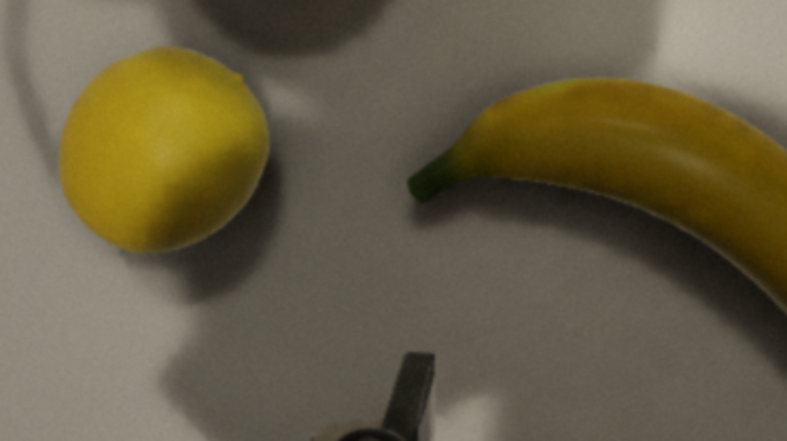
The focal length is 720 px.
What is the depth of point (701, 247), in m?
0.244
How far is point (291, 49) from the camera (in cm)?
22.8
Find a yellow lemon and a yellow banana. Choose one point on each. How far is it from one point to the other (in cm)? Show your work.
Yellow lemon: pixel (155, 134), depth ≈ 18.3 cm
Yellow banana: pixel (754, 174), depth ≈ 20.1 cm
Gap in the image plane ≈ 16.0 cm
Depth gap = 20.1 − 18.3 = 1.8 cm
Distance = √(gap in the image plane² + depth gap²) = √(16.0² + 1.8²) = 16.1 cm
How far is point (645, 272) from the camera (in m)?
0.246
